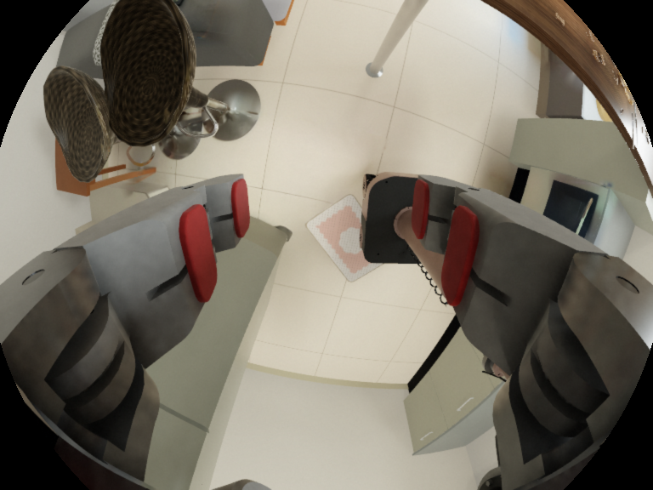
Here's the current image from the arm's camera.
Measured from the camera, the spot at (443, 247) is 106 mm away.
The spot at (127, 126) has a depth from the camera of 538 mm.
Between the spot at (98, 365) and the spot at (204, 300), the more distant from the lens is the spot at (204, 300).
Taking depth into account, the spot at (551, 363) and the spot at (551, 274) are 20 mm apart.
